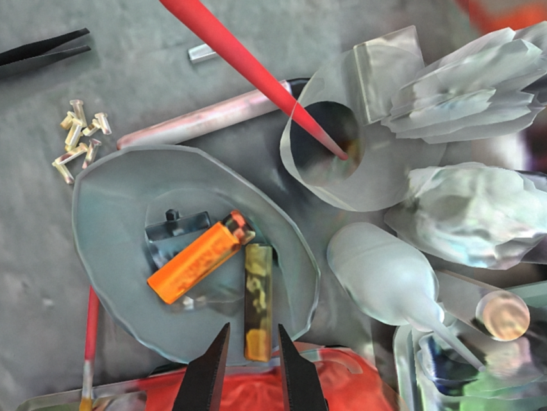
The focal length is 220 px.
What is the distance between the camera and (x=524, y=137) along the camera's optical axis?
16.3 centimetres

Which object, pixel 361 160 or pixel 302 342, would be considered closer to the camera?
pixel 361 160

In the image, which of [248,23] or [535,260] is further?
[248,23]

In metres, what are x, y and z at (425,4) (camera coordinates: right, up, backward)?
(0.092, 0.123, -0.143)

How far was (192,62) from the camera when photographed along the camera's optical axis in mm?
138

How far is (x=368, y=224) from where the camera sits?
15.9 cm

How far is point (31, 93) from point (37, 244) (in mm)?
107

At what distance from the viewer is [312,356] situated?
0.160 meters

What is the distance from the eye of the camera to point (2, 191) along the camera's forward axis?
14.8 centimetres

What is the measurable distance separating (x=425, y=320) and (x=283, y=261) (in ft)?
0.287

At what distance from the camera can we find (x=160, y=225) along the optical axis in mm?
151

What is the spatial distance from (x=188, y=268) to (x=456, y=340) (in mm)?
141

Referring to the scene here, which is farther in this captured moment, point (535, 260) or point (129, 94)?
point (129, 94)

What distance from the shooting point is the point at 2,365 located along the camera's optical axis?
175 millimetres

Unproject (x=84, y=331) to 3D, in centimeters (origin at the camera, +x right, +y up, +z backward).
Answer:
(-15.5, -10.3, -17.2)

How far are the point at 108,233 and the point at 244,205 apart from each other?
93mm

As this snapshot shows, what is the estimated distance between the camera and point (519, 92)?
0.095 meters
